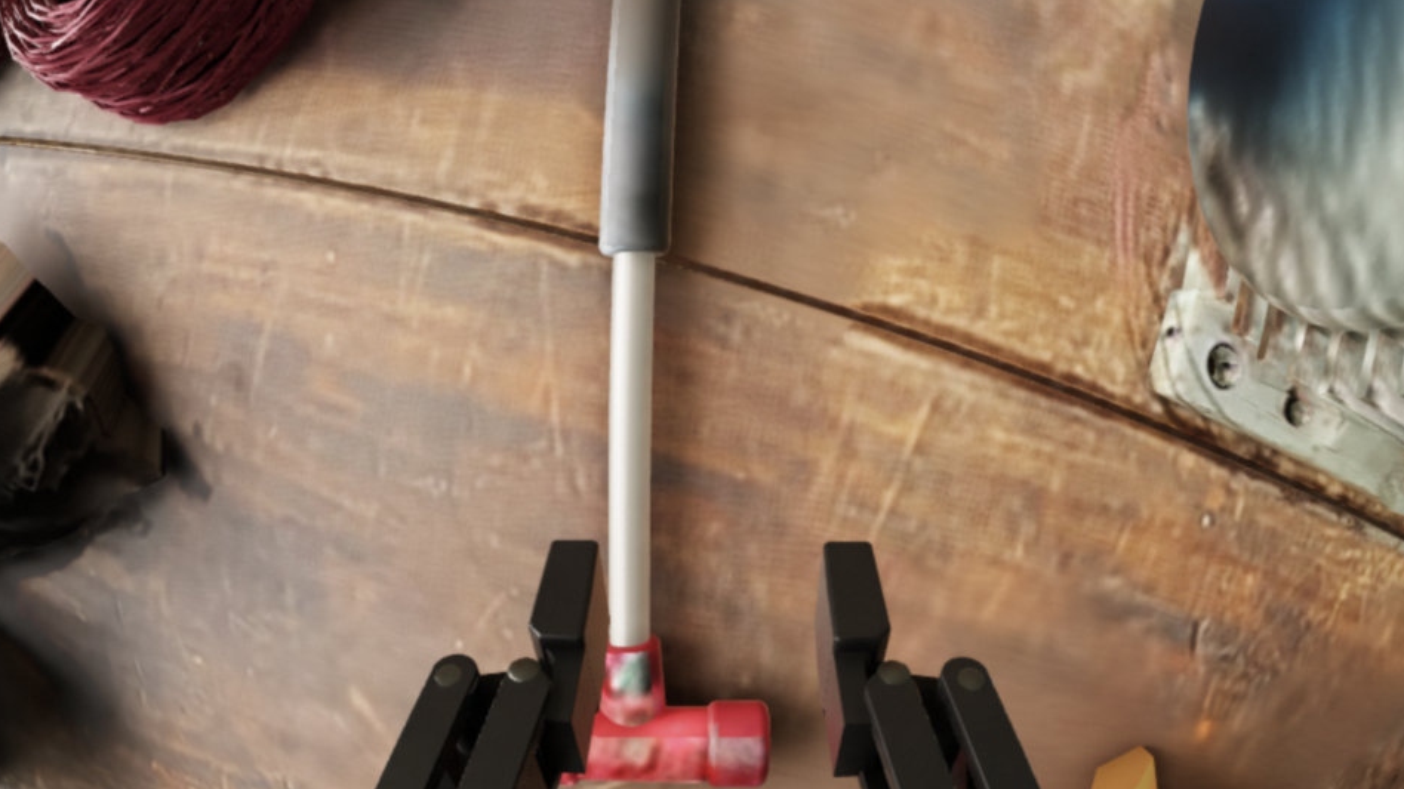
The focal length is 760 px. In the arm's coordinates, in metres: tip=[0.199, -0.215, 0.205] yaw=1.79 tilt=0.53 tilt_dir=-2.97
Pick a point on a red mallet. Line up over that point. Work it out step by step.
Red mallet: at (646, 2)
Going straight down, the gripper lands at: (707, 479)
Error right in the image ≈ -0.021 m
Error up in the image ≈ 0.160 m
Image right, in the arm's axes = (cos(yaw), sin(yaw)) = (cos(1.79), sin(1.79)) = (-0.217, 0.976)
Image up, in the arm's axes = (-sin(yaw), cos(yaw)) = (-0.976, -0.217)
Move = error right × image right + error up × image up = -0.021 × (-0.217, 0.976) + 0.160 × (-0.976, -0.217) = (-0.152, -0.055) m
Goal = tip + move = (0.199, -0.215) + (-0.152, -0.055) = (0.047, -0.270) m
Distance to move = √((-0.152)² + (-0.055)²) = 0.162 m
Lined up before the move (within 0.02 m)? 0.162 ≥ 0.02, so no
